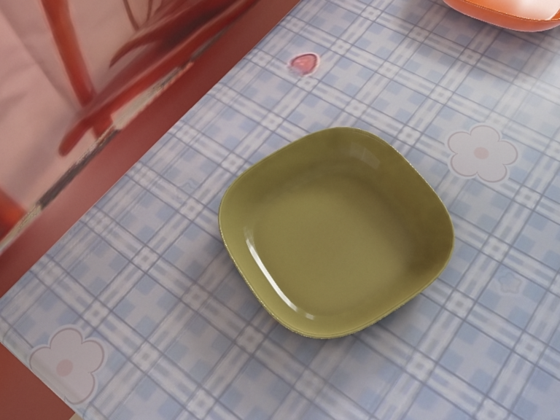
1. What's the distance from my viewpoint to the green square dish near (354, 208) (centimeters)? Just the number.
40.8
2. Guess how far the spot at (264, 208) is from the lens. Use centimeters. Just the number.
41.4
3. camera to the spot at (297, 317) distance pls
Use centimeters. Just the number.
36.7
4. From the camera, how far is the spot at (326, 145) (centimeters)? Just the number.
41.9
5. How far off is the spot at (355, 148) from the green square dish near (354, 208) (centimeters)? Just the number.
4.7
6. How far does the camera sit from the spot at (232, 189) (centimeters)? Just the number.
39.5
